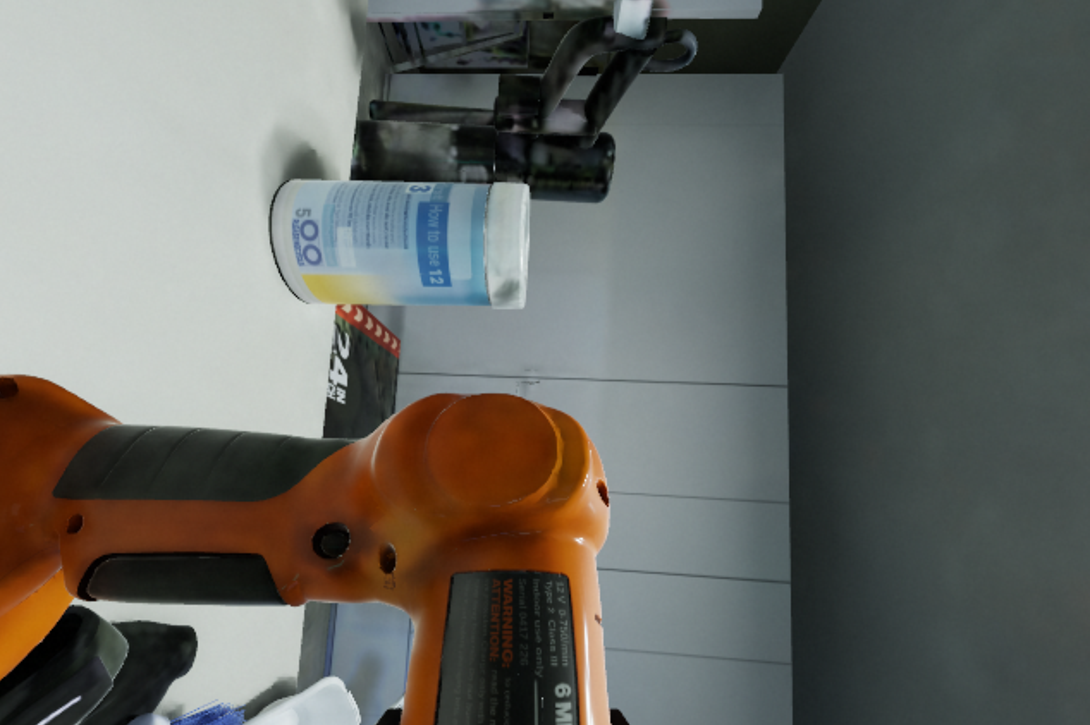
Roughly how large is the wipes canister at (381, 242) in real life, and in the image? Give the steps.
True size ≈ 18.0 cm
Edges: (269, 241), (486, 244)
Size in pixels = √((486 - 269)² + (244 - 241)²) = 217 px
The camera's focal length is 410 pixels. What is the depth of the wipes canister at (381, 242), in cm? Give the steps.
Distance = focal length × true size / size in pixels = 410 × 18.0 / 217 = 34.0 cm
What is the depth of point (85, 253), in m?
0.204
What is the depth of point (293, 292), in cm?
37.1
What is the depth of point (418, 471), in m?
0.105
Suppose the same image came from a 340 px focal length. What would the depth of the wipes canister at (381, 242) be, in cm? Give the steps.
Distance = focal length × true size / size in pixels = 340 × 18.0 / 217 = 28.2 cm
